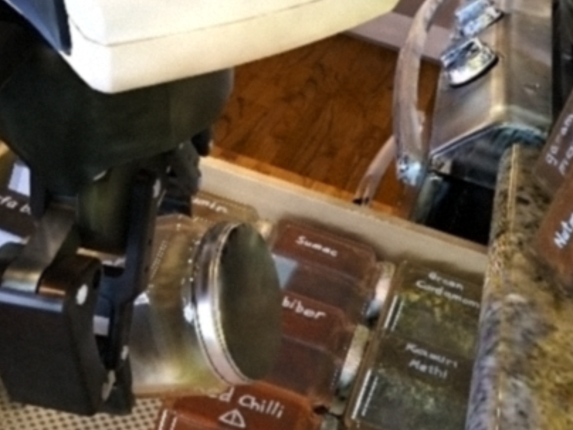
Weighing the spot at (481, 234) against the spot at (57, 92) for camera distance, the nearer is the spot at (57, 92).
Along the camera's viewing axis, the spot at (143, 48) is 104mm out.
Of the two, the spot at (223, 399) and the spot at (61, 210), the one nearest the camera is the spot at (61, 210).
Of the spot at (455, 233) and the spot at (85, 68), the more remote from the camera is the spot at (455, 233).
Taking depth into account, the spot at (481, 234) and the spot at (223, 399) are 297mm apart.
